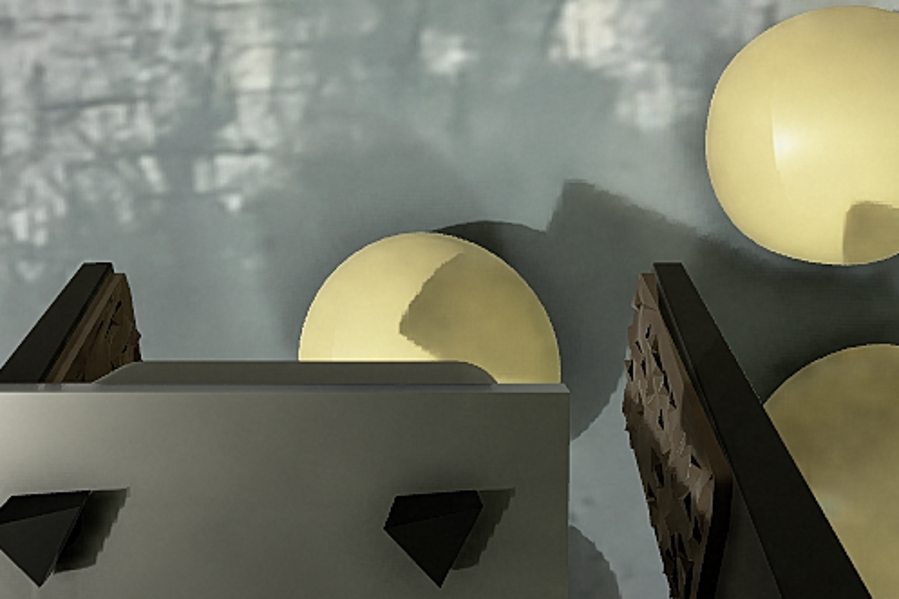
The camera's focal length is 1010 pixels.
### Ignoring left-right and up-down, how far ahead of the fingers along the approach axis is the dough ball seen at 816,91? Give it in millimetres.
Around 76 millimetres forward.

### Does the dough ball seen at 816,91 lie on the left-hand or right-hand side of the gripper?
Pretty sure it's right.

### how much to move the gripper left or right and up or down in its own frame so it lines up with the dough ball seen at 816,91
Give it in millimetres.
Shift 85 millimetres right and 13 millimetres up.

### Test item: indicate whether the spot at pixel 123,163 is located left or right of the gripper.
The spot at pixel 123,163? left.

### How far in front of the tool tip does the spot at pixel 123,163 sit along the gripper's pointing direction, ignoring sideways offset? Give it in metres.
Something like 0.104 metres.

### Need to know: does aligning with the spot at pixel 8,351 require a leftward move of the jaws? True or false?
True.

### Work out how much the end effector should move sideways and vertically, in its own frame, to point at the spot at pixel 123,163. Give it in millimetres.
You'd move 69 millimetres left and 15 millimetres down.

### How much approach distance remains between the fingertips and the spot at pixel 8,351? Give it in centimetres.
About 8.3 centimetres along the axis.

